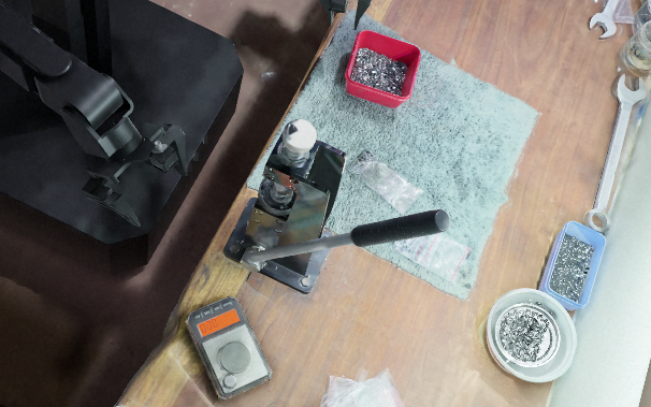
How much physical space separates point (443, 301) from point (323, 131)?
1.130ft

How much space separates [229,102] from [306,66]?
383mm

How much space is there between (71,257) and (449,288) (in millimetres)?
1048

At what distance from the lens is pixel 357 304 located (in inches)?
52.02

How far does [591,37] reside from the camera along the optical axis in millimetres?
1630

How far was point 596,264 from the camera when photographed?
138.8 cm

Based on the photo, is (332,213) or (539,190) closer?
(332,213)

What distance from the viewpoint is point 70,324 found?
77.27 inches

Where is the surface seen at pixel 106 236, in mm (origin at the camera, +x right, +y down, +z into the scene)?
(-471, 72, 1816)

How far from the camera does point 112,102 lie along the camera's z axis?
108.1cm

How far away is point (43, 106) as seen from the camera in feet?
6.247

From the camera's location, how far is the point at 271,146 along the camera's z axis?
139.6cm

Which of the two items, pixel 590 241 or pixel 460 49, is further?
pixel 460 49

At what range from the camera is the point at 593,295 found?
135.9cm

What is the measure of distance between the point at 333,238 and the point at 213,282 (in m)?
0.284

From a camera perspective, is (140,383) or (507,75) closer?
(140,383)

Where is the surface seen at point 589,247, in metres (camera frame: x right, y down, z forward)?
(0.442, 0.074, 1.421)

